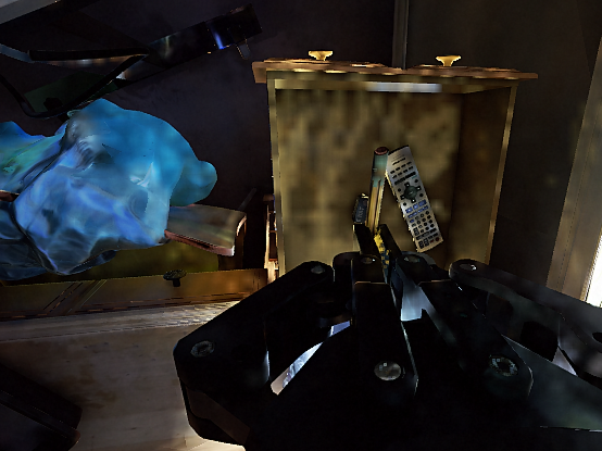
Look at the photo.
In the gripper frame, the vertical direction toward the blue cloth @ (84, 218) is down.
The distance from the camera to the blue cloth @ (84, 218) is 30.6 cm.
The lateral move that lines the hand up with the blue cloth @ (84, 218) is 23.2 cm left.
